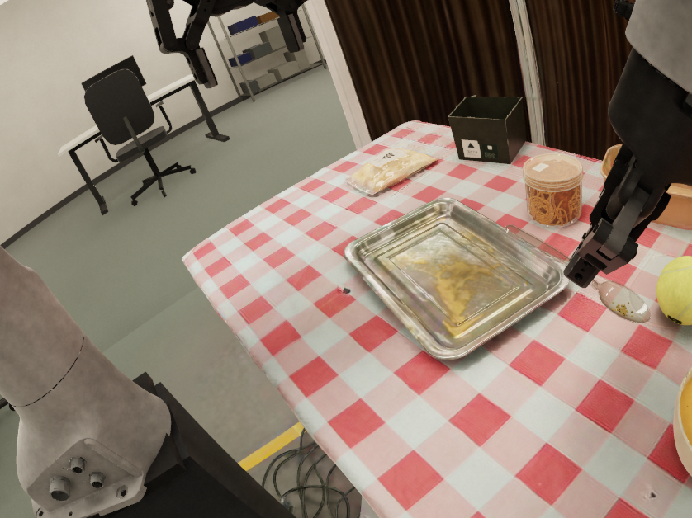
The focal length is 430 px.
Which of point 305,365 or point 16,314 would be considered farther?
point 305,365

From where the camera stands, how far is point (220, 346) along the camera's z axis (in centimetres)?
157.2

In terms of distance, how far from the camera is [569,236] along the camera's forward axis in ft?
1.609

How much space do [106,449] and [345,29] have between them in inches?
38.56

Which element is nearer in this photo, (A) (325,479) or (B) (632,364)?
(B) (632,364)

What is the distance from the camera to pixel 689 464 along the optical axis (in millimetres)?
203

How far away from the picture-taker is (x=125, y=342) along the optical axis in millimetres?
1783

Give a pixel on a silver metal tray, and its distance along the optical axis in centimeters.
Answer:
(423, 264), 53.2 centimeters

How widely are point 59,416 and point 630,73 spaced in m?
0.492

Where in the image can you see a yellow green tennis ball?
(686,289)

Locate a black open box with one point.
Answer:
(500, 136)

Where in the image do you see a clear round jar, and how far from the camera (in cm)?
(563,208), 49.0 cm

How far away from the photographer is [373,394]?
39.8 centimetres

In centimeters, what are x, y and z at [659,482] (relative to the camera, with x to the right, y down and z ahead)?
(24.4, 16.7, 23.5)

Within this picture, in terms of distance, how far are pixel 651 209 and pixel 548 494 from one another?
220 mm

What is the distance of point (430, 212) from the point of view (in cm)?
60.4

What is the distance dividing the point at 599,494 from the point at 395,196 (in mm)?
535

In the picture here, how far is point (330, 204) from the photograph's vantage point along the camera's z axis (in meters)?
0.740

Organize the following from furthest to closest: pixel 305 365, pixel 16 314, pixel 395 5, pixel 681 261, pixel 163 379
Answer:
pixel 163 379 > pixel 395 5 > pixel 305 365 > pixel 681 261 > pixel 16 314

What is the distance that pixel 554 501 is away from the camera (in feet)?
0.853

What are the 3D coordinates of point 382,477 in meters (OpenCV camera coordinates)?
(0.033, 0.182, 0.324)

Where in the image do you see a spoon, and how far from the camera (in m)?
(628, 303), 0.276 m
